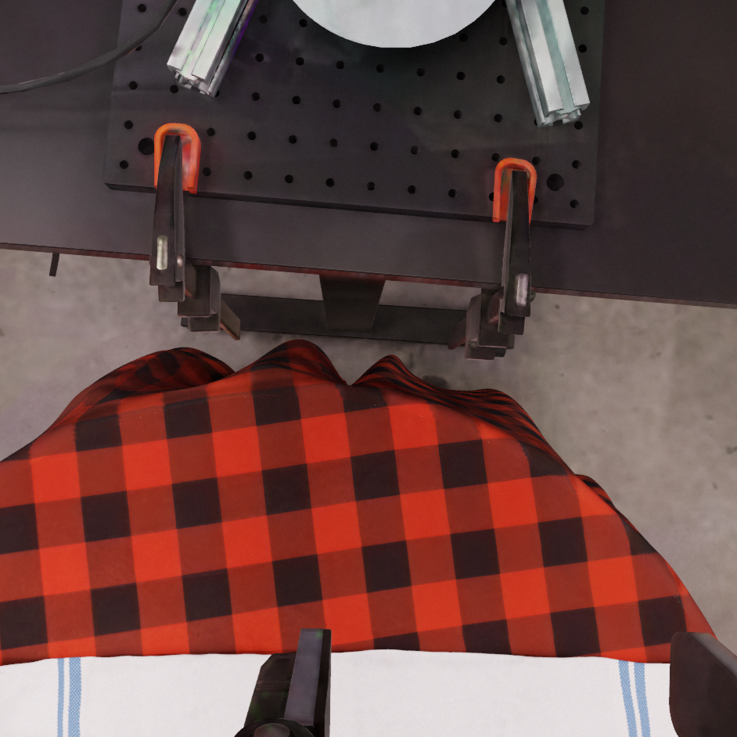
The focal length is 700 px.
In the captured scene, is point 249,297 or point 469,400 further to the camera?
point 249,297

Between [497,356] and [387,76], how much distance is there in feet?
3.227

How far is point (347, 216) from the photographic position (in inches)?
17.46

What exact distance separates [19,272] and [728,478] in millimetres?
1467

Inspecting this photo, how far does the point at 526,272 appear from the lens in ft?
1.307

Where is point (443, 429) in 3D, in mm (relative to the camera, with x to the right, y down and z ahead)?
(69, 56, 646)

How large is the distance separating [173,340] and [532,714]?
0.991 m

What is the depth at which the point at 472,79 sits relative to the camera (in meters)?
0.440

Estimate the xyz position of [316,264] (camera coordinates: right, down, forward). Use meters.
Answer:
(-0.033, -0.065, 0.440)

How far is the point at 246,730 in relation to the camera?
0.347 feet

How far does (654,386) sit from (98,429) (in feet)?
3.720

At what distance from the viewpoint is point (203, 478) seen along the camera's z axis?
0.633 meters

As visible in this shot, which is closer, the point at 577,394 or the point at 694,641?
the point at 694,641

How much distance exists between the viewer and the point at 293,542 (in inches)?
24.89

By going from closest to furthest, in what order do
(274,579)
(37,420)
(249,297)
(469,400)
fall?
(274,579), (469,400), (249,297), (37,420)

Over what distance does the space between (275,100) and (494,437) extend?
0.359m

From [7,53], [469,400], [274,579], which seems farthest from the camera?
[469,400]

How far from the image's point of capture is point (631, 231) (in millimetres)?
450

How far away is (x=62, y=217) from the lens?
1.431ft

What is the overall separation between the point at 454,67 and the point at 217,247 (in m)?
0.189

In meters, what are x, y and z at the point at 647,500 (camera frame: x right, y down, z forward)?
(0.552, 0.261, 1.398)

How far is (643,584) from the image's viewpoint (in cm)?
64.3

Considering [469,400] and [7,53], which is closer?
[7,53]
